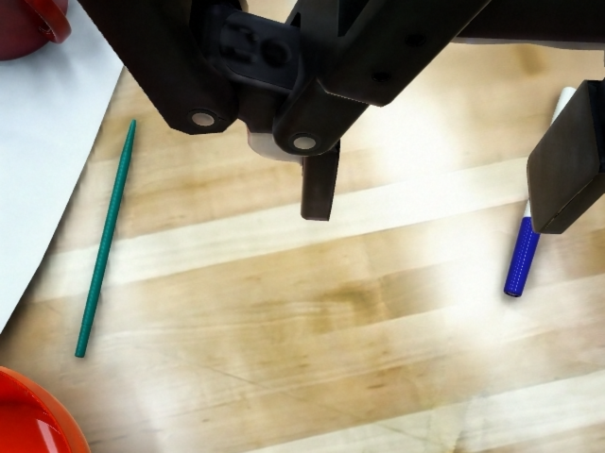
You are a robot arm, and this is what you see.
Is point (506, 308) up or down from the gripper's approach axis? Up
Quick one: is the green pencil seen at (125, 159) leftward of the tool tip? Yes
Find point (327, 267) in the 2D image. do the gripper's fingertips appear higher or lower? Higher
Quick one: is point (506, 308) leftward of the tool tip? No
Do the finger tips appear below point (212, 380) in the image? No
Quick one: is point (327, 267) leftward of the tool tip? Yes
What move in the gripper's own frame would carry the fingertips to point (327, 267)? Left by 12 mm, up by 56 mm and forward by 207 mm
